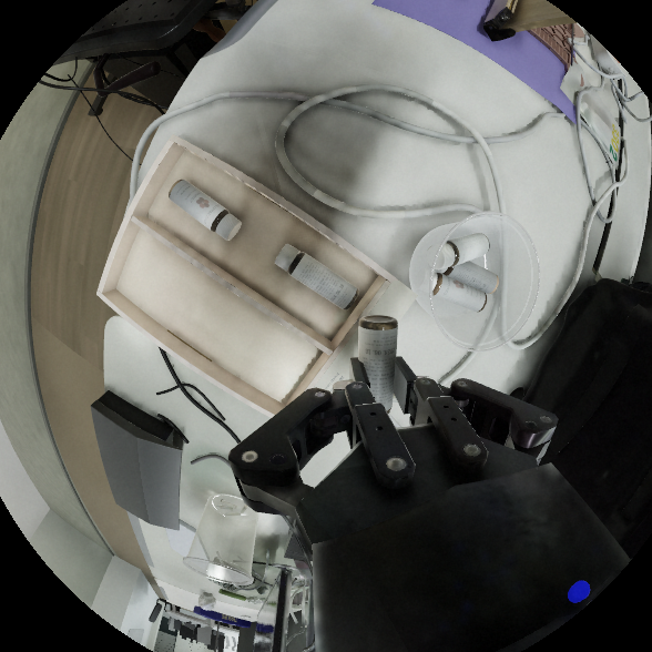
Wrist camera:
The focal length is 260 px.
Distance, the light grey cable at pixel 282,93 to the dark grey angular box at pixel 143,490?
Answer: 56.2 centimeters
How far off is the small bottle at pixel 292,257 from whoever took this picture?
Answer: Its depth is about 21.5 centimeters.
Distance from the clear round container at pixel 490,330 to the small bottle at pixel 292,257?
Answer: It's about 19.4 centimeters.
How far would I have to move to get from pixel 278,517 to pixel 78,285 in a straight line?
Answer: 145.0 centimeters or so.
